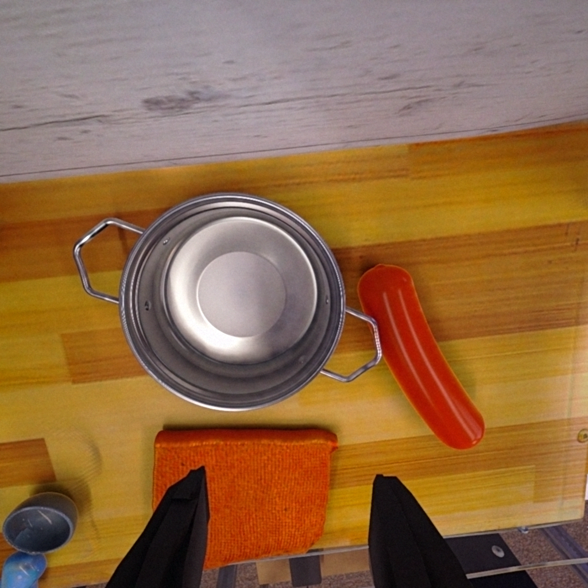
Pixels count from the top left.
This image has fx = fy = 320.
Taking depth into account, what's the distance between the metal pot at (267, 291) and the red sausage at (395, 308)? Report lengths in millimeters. 65
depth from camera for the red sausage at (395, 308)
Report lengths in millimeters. 146
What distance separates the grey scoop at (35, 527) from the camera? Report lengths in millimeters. 186
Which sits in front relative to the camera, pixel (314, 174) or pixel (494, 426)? pixel (314, 174)
